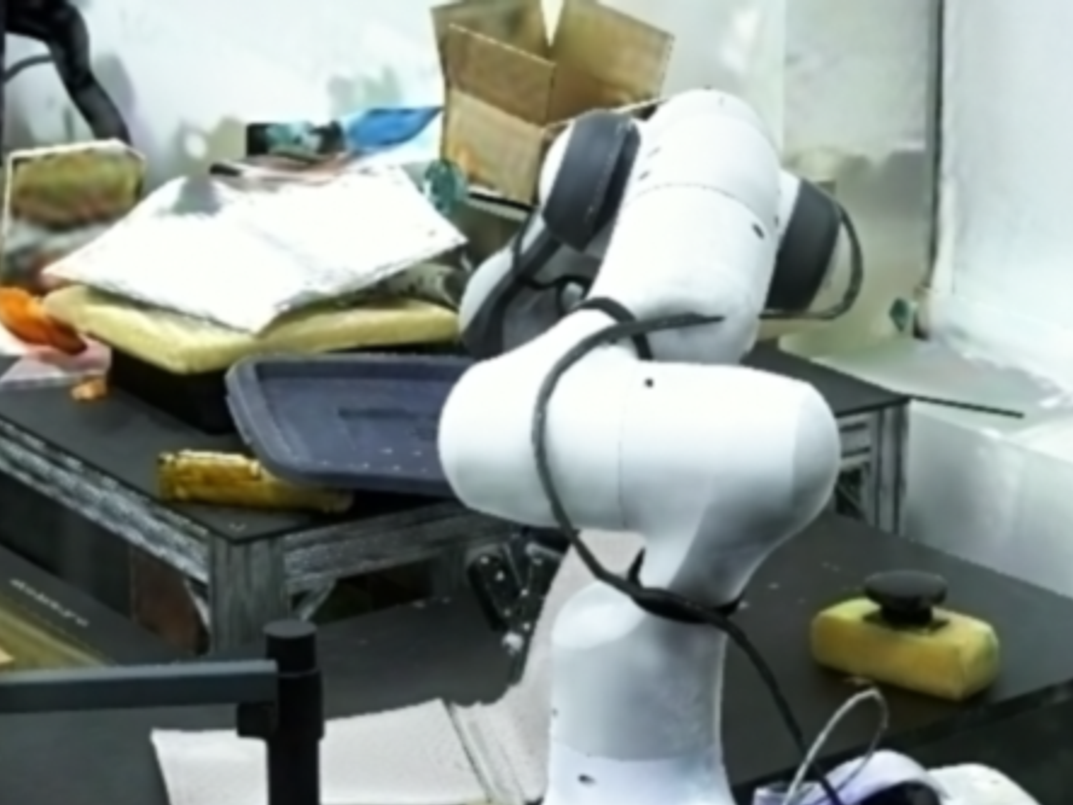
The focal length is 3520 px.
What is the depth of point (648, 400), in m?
2.194
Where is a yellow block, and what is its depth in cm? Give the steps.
Pixel: (934, 641)
Endpoints: (831, 608), (997, 652)
Size in pixels = √((997 - 831)² + (652 - 608)²) = 172 px
Real size ≈ 14.9 cm
Distance from the camera = focal length × real size / size in pixels = 3520 × 14.9 / 172 = 304.9 cm
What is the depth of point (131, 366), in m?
3.448
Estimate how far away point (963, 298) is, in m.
3.861
